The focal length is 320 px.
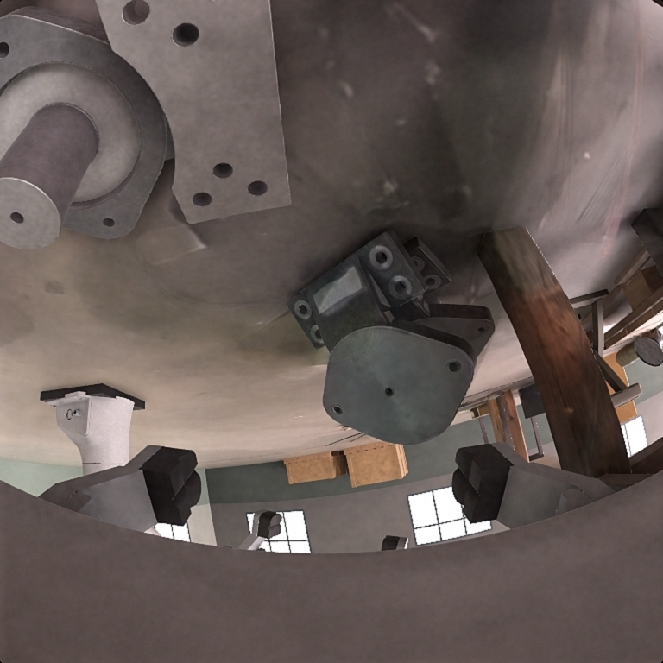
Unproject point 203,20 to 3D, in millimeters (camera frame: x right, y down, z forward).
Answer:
(-47, -115, 72)

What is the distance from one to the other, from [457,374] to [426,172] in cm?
16.9

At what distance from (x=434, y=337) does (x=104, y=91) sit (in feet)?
0.949

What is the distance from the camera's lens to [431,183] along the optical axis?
0.233 metres

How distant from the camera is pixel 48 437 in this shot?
108.7 centimetres

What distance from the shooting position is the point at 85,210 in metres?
0.160

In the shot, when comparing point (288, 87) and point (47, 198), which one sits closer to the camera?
point (47, 198)

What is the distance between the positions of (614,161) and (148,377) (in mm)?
752

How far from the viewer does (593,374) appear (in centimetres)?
22.0

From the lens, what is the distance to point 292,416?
116.6cm

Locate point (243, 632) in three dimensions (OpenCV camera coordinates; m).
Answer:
(-0.009, 0.031, 0.022)

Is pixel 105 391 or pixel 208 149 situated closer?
pixel 208 149

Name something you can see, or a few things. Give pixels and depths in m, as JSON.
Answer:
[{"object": "wooden furniture", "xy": [535, 285], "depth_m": 0.266}, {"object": "grey metal bracket", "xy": [407, 384], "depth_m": 0.291}]

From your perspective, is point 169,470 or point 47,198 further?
point 47,198

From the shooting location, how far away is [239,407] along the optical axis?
2.894 ft

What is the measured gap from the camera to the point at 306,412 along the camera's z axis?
1.126 meters

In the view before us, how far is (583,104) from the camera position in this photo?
0.150 metres

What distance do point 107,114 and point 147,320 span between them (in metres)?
0.275
